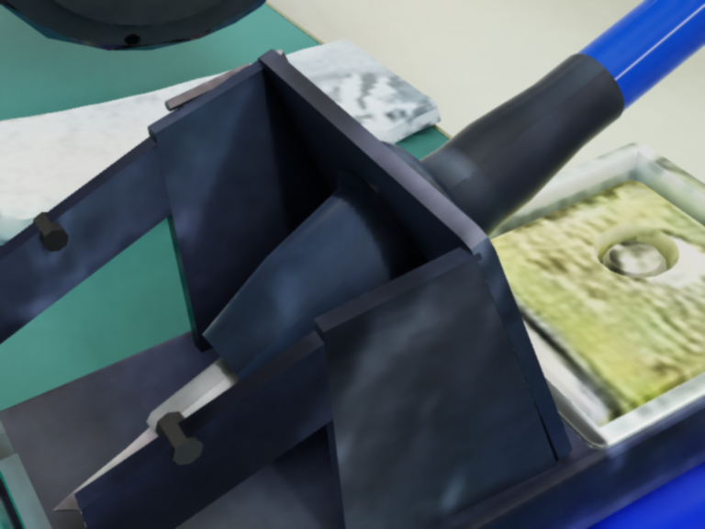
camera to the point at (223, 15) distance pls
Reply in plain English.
It's 10.5 in away.
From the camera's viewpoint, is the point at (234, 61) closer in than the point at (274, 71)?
No.
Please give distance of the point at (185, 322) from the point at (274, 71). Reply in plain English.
The distance is about 8.5 in.
